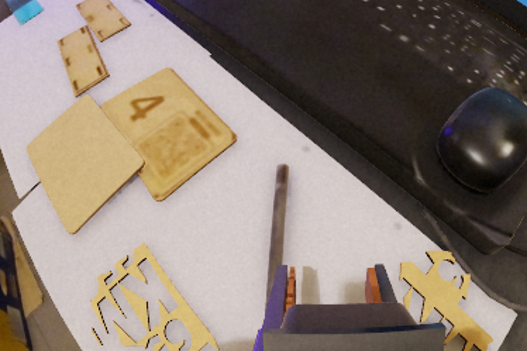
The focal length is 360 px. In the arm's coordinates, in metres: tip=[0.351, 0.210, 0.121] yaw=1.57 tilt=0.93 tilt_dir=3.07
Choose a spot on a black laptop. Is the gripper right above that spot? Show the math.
Black laptop: at (364, 62)
Going straight down, the gripper lands at: (318, 301)
Gap right in the image ≈ 0.034 m
Gap up in the image ≈ 0.169 m
Image right, in the arm's axes = (cos(yaw), sin(yaw)) = (cos(1.57), sin(1.57)) = (0.001, 1.000)
Image up, in the arm's axes = (-sin(yaw), cos(yaw)) = (-1.000, 0.001)
Move = gap right × image right + gap up × image up = 0.034 × (0.001, 1.000) + 0.169 × (-1.000, 0.001) = (-0.169, 0.034) m
Target = tip + move = (0.351, 0.210) + (-0.169, 0.034) = (0.182, 0.244) m
Distance to move = √((-0.169)² + 0.034²) = 0.172 m
Lined up (within 0.02 m)? 0.172 ≥ 0.02, so no
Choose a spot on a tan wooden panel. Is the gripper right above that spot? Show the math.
Tan wooden panel: at (176, 137)
Going straight down, the gripper lands at: (318, 301)
Gap right in the image ≈ -0.097 m
Gap up in the image ≈ 0.104 m
Image right, in the arm's axes = (cos(yaw), sin(yaw)) = (cos(1.57), sin(1.57)) = (0.001, 1.000)
Image up, in the arm's axes = (-sin(yaw), cos(yaw)) = (-1.000, 0.001)
Move = gap right × image right + gap up × image up = -0.097 × (0.001, 1.000) + 0.104 × (-1.000, 0.001) = (-0.104, -0.097) m
Target = tip + move = (0.351, 0.210) + (-0.104, -0.097) = (0.247, 0.113) m
Distance to move = √((-0.104)² + (-0.097)²) = 0.142 m
Lined up (within 0.02 m)? 0.142 ≥ 0.02, so no
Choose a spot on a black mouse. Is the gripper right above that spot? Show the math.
Black mouse: at (482, 157)
Going straight down, the gripper lands at: (318, 301)
Gap right in the image ≈ 0.090 m
Gap up in the image ≈ 0.069 m
Image right, in the arm's axes = (cos(yaw), sin(yaw)) = (cos(1.57), sin(1.57)) = (0.001, 1.000)
Image up, in the arm's axes = (-sin(yaw), cos(yaw)) = (-1.000, 0.001)
Move = gap right × image right + gap up × image up = 0.090 × (0.001, 1.000) + 0.069 × (-1.000, 0.001) = (-0.069, 0.090) m
Target = tip + move = (0.351, 0.210) + (-0.069, 0.090) = (0.282, 0.300) m
Distance to move = √((-0.069)² + 0.090²) = 0.113 m
Lined up (within 0.02 m)? 0.113 ≥ 0.02, so no
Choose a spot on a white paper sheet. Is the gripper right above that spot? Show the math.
White paper sheet: at (41, 85)
Going straight down, the gripper lands at: (318, 301)
Gap right in the image ≈ -0.252 m
Gap up in the image ≈ 0.161 m
Image right, in the arm's axes = (cos(yaw), sin(yaw)) = (cos(1.57), sin(1.57)) = (0.001, 1.000)
Image up, in the arm's axes = (-sin(yaw), cos(yaw)) = (-1.000, 0.001)
Move = gap right × image right + gap up × image up = -0.252 × (0.001, 1.000) + 0.161 × (-1.000, 0.001) = (-0.161, -0.252) m
Target = tip + move = (0.351, 0.210) + (-0.161, -0.252) = (0.190, -0.042) m
Distance to move = √((-0.161)² + (-0.252)²) = 0.299 m
Lined up (within 0.02 m)? 0.299 ≥ 0.02, so no
